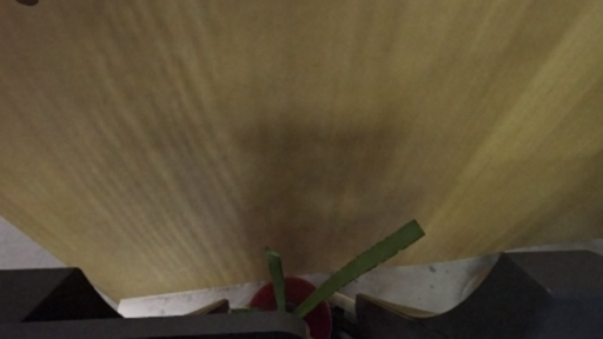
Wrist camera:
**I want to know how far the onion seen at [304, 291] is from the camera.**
Its depth is about 154 mm.

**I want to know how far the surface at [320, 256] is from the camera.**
Its depth is about 179 mm.

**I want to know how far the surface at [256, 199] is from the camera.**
Its depth is about 126 mm.

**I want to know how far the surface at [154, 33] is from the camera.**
Its depth is about 70 mm.

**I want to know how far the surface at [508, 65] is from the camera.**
Its depth is about 91 mm.

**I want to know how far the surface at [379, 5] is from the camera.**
Its depth is about 73 mm.

